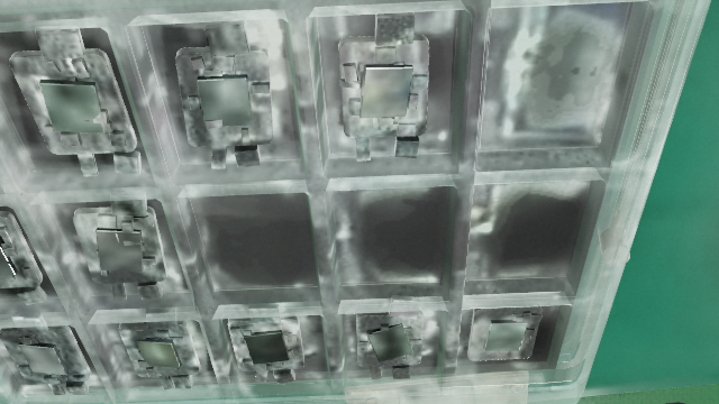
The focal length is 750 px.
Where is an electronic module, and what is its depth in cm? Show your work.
Pixel: (119, 258)
Opposite edges: (86, 260), (161, 243)
Size in pixels = √((161 - 86)² + (260 - 243)²) = 77 px
Actual size ≈ 3.1 cm
Distance from the camera = focal length · actual size / size in pixels = 750 · 3.1 / 77 = 30.2 cm
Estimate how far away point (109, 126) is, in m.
0.242
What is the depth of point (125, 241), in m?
0.278
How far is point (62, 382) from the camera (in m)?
0.342
